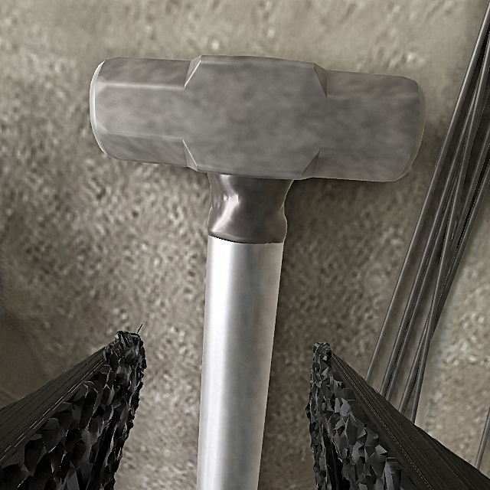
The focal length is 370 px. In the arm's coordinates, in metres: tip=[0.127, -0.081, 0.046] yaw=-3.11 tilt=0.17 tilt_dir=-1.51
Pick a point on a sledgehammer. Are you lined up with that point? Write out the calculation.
Sledgehammer: pixel (341, 127)
Where the gripper would land: (229, 330)
Gap right in the picture ≈ 0.023 m
Gap up in the picture ≈ 0.060 m
Picture right, in the arm's axes = (cos(yaw), sin(yaw)) = (cos(-3.11), sin(-3.11)) = (-1.000, -0.032)
Picture up, in the arm's axes = (-sin(yaw), cos(yaw)) = (0.032, -1.000)
Move = gap right × picture right + gap up × picture up = 0.023 × (-1.000, -0.032) + 0.060 × (0.032, -1.000) = (-0.021, -0.061) m
Goal = tip + move = (0.127, -0.081) + (-0.021, -0.061) = (0.106, -0.142) m
Length of the move = √((-0.021)² + (-0.061)²) = 0.065 m
Lined up (within 0.02 m)? 0.065 ≥ 0.02, so no
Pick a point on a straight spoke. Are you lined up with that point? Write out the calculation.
Straight spoke: pixel (465, 204)
Where the gripper would land: (229, 330)
Gap right in the picture ≈ 0.072 m
Gap up in the picture ≈ 0.041 m
Picture right, in the arm's axes = (cos(yaw), sin(yaw)) = (cos(-3.11), sin(-3.11)) = (-1.000, -0.032)
Picture up, in the arm's axes = (-sin(yaw), cos(yaw)) = (0.032, -1.000)
Move = gap right × picture right + gap up × picture up = 0.072 × (-1.000, -0.032) + 0.041 × (0.032, -1.000) = (-0.071, -0.043) m
Goal = tip + move = (0.127, -0.081) + (-0.071, -0.043) = (0.056, -0.124) m
Length of the move = √((-0.071)² + (-0.043)²) = 0.083 m
Lined up (within 0.02 m)? 0.083 ≥ 0.02, so no
